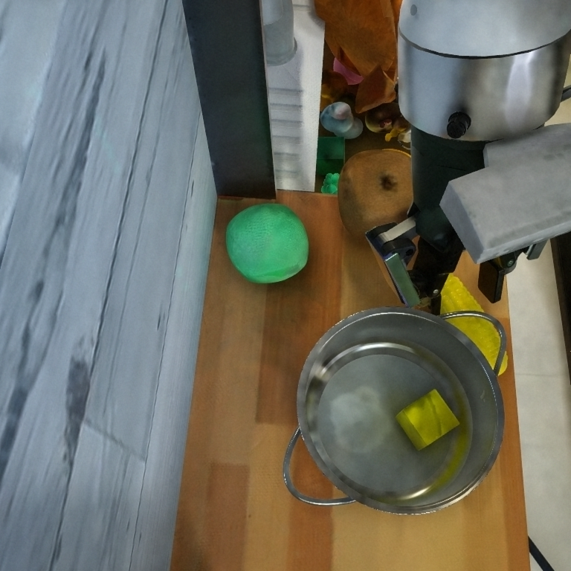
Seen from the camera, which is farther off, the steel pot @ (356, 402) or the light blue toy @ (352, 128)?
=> The light blue toy is the farther one.
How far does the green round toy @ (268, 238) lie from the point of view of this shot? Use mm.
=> Depth: 435 mm.
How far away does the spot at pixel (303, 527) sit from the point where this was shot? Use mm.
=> Around 415 mm.
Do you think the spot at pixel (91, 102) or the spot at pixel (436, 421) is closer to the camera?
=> The closer one is the spot at pixel (91, 102).
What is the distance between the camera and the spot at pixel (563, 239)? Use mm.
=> 1119 mm, roughly.
